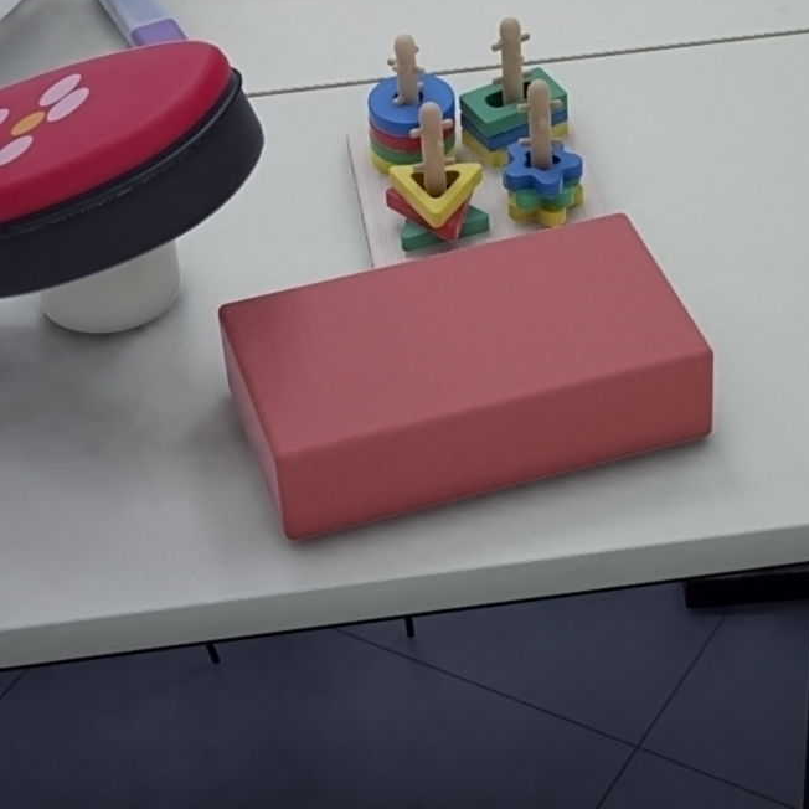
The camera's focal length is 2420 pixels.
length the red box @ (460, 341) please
About 8.0 inches.

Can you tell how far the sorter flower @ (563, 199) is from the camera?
About 47.2 inches.

